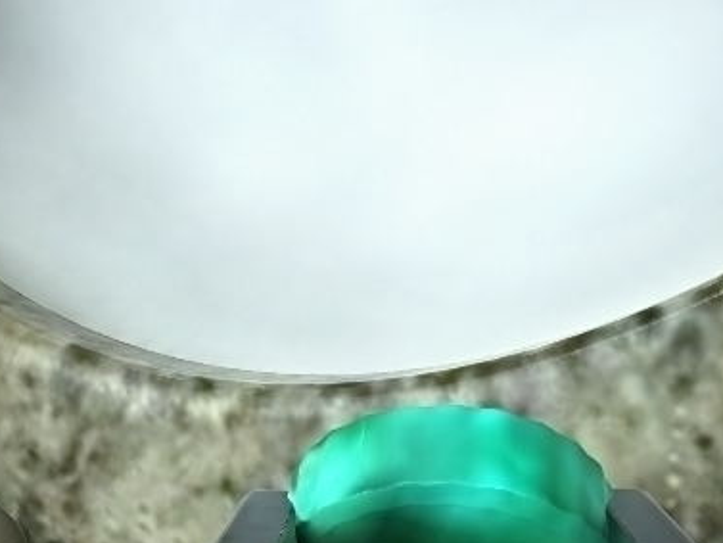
Depth estimate for the spot at [69, 390], please. Tell me briefly. Somewhere near 23.6 cm.
Compute the norm of the vector from the spot at [54, 281] to the spot at [557, 298]. Tell me briefly. Straight line: 12.5 cm.
The spot at [419, 296] vs the spot at [397, 390], which is nearer the lens? Tell me briefly. The spot at [397, 390], it seems.
What's the distance between the spot at [397, 390] and the spot at [419, 296]? Tell me briefly. The distance is about 7.7 cm.
Let me know the depth of the spot at [54, 281]. Tell me briefly. I'd say 28.8 cm.
Depth to the spot at [557, 298], please. Tell me briefly. It's 26.1 cm away.
